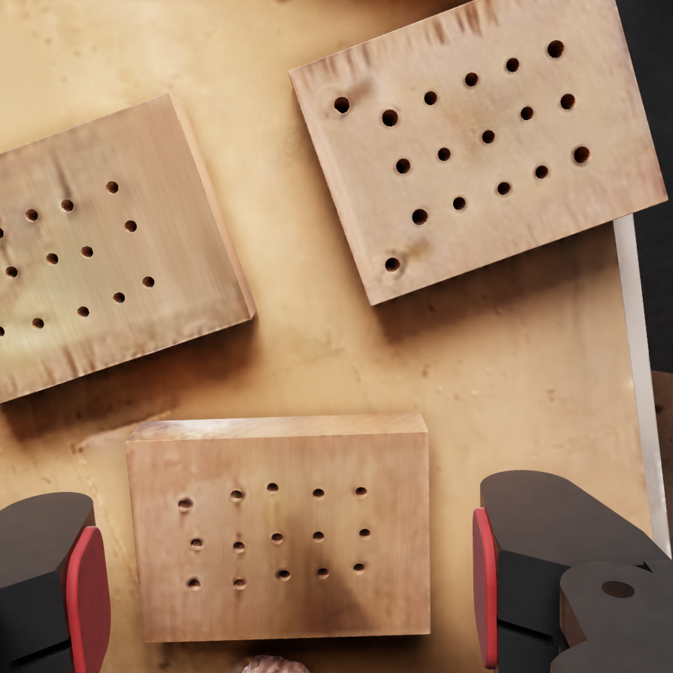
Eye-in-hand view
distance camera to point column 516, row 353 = 0.223 m
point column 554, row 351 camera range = 0.223 m
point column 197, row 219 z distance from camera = 0.194 m
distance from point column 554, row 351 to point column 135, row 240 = 0.132 m
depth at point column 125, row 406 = 0.224 m
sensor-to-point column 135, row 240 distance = 0.195 m
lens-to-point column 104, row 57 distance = 0.204 m
